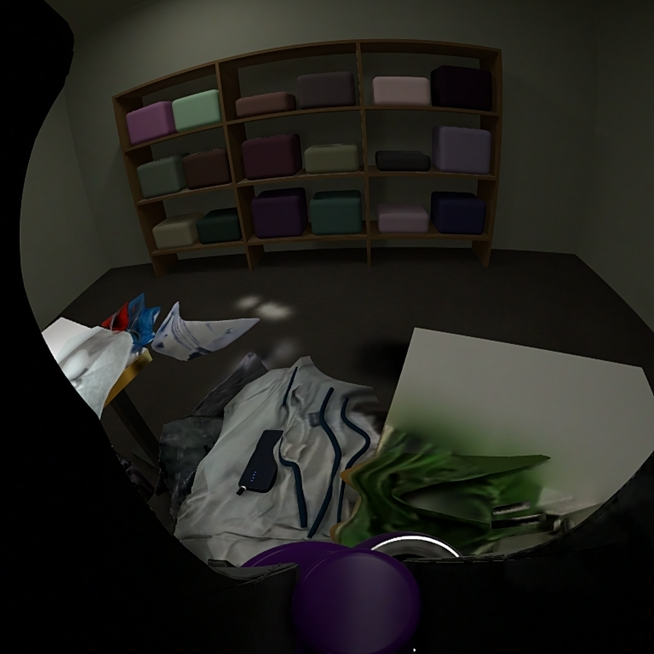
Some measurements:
Q: How far should you strafe to line up with the green cloth at (385,507)? [cm] Format: JSON Use signs: + is right.
A: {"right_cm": 7.5}
Q: How far forward until the jaws are level with the green cloth at (385,507)? [cm] Format: JSON
A: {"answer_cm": 32.4}
